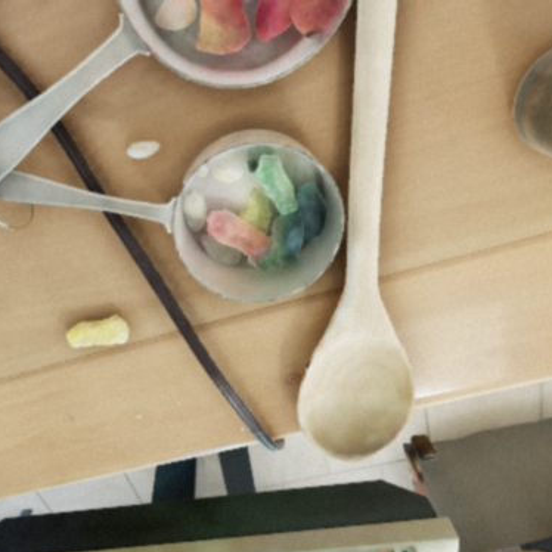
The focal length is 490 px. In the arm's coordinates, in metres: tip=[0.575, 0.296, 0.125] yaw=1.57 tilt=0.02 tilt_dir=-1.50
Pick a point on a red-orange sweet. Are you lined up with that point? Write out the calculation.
Red-orange sweet: at (226, 232)
Spot straight below the gripper: (224, 248)
Error right in the picture ≈ 0.001 m
Error up in the picture ≈ 0.009 m
Picture right, in the arm's axes = (cos(yaw), sin(yaw)) = (cos(1.57), sin(1.57)) = (0.001, 1.000)
Picture up, in the arm's axes = (-sin(yaw), cos(yaw)) = (-1.000, 0.001)
Move = error right × picture right + error up × picture up = 0.001 × (0.001, 1.000) + 0.009 × (-1.000, 0.001) = (-0.009, 0.001) m
New position = tip + move = (0.575, 0.296) + (-0.009, 0.001) = (0.566, 0.297) m
Distance to move = √((-0.009)² + 0.001²) = 0.009 m
Lined up (within 0.02 m)? 0.009 < 0.02, so yes
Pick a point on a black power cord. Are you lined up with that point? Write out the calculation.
Black power cord: at (146, 272)
Spot straight below the gripper: (224, 248)
Error right in the picture ≈ -0.031 m
Error up in the picture ≈ -0.005 m
Picture right, in the arm's axes = (cos(yaw), sin(yaw)) = (cos(1.57), sin(1.57)) = (0.001, 1.000)
Picture up, in the arm's axes = (-sin(yaw), cos(yaw)) = (-1.000, 0.001)
Move = error right × picture right + error up × picture up = -0.031 × (0.001, 1.000) + (-0.005) × (-1.000, 0.001) = (0.005, -0.031) m
New position = tip + move = (0.575, 0.296) + (0.005, -0.031) = (0.580, 0.265) m
Distance to move = √(0.005² + (-0.031)²) = 0.031 m
Lined up (within 0.02 m)? 0.031 ≥ 0.02, so no
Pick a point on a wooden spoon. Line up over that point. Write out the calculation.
Wooden spoon: at (346, 384)
Spot straight below the gripper: (224, 248)
Error right in the picture ≈ 0.059 m
Error up in the picture ≈ -0.067 m
Picture right, in the arm's axes = (cos(yaw), sin(yaw)) = (cos(1.57), sin(1.57)) = (0.001, 1.000)
Picture up, in the arm's axes = (-sin(yaw), cos(yaw)) = (-1.000, 0.001)
Move = error right × picture right + error up × picture up = 0.059 × (0.001, 1.000) + (-0.067) × (-1.000, 0.001) = (0.067, 0.059) m
New position = tip + move = (0.575, 0.296) + (0.067, 0.059) = (0.642, 0.355) m
Distance to move = √(0.067² + 0.059²) = 0.089 m
Lined up to begin with (within 0.02 m)? 0.089 ≥ 0.02, so no
